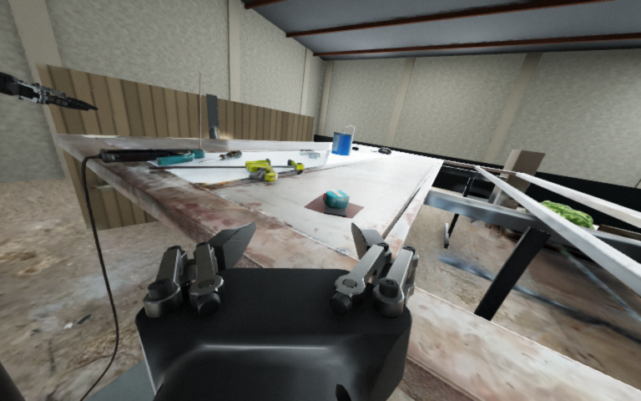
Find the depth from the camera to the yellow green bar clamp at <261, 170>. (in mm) 662 mm
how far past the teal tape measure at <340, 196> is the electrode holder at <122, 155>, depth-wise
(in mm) 109 mm
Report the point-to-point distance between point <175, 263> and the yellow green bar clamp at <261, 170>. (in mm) 609 mm
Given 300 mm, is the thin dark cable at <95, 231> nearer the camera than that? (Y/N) N
